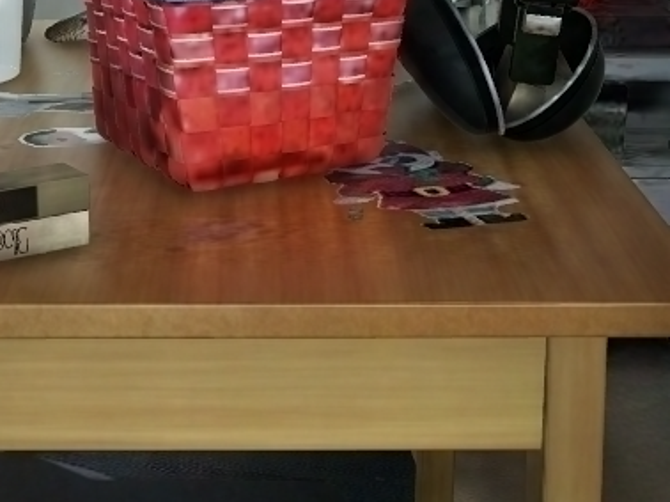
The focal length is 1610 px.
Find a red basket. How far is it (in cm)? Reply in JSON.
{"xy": [272, 84], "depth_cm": 74.1}
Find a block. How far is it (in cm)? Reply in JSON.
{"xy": [13, 201], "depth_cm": 64.2}
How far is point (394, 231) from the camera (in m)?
0.679
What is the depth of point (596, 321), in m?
0.595
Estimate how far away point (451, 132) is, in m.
0.842
